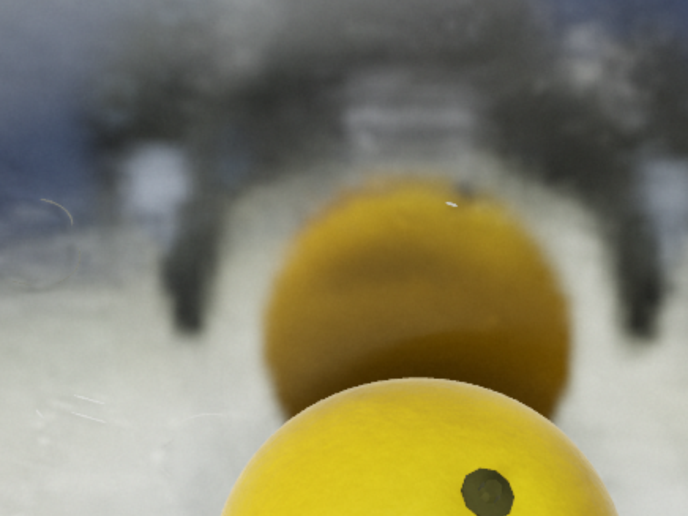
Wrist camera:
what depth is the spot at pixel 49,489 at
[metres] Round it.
0.17
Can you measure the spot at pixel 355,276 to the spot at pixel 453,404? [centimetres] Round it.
3
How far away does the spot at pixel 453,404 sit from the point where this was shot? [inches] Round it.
5
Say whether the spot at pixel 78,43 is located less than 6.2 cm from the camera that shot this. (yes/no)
No.
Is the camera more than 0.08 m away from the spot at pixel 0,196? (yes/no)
Yes.
